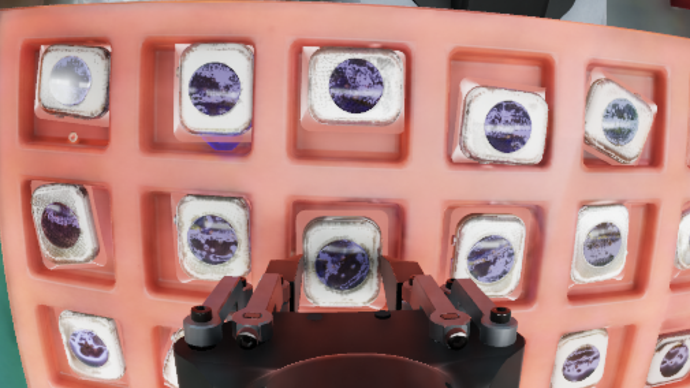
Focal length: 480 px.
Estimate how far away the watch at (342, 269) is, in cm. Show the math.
Real size ≈ 4.8 cm
Opposite edges: (342, 210), (342, 307)
Size in pixels = 307 - 210 = 97 px
Depth = focal length * real size / size in pixels = 480 * 4.8 / 97 = 23.8 cm
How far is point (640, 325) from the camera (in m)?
0.233
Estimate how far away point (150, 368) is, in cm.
22.6
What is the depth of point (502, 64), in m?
0.237
